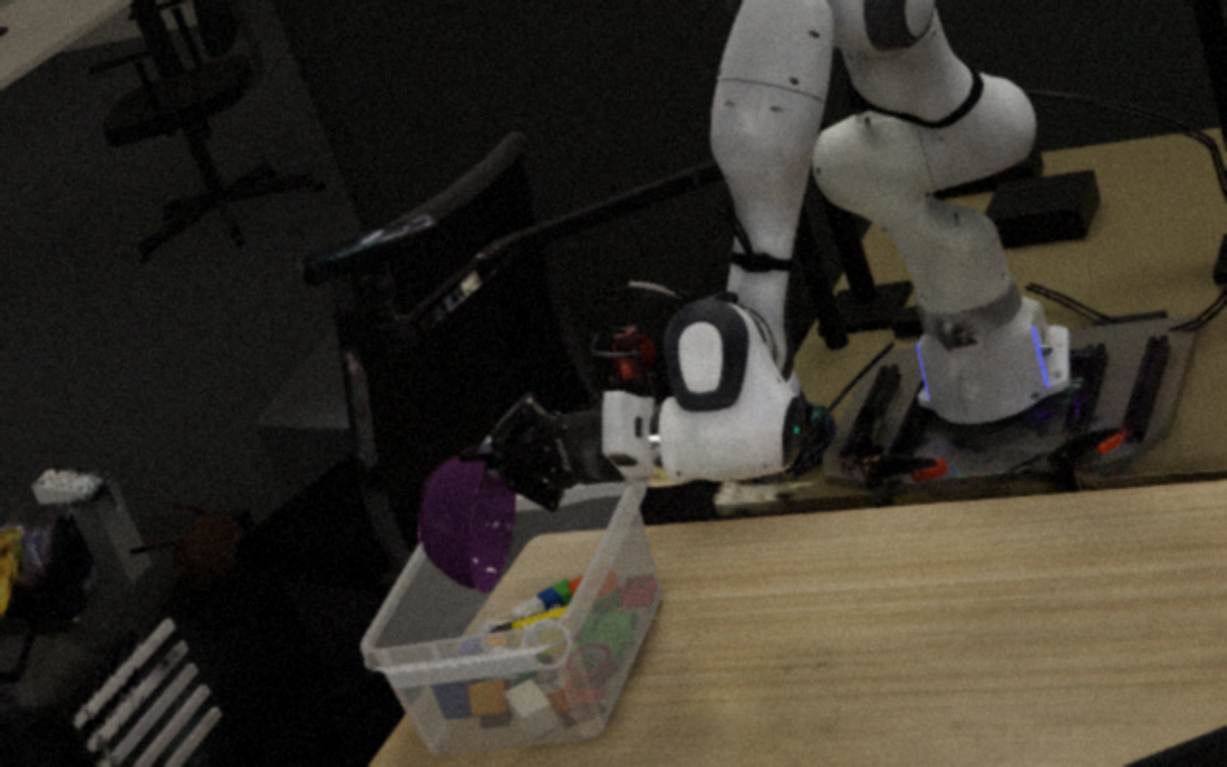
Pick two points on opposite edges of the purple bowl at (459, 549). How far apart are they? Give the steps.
Real size ~ 12.7 cm
Edges: (453, 580), (477, 462)
Size in pixels = sqrt((477 - 453)**2 + (580 - 462)**2) = 120 px
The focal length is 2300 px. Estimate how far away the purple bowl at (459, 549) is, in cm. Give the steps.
Distance from the camera = focal length * real size / size in pixels = 2300 * 12.7 / 120 = 243.4 cm
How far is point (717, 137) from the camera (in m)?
2.271
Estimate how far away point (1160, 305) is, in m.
2.928
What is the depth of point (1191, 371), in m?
2.760
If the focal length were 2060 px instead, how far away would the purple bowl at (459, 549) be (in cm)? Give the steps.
Distance from the camera = focal length * real size / size in pixels = 2060 * 12.7 / 120 = 218.0 cm
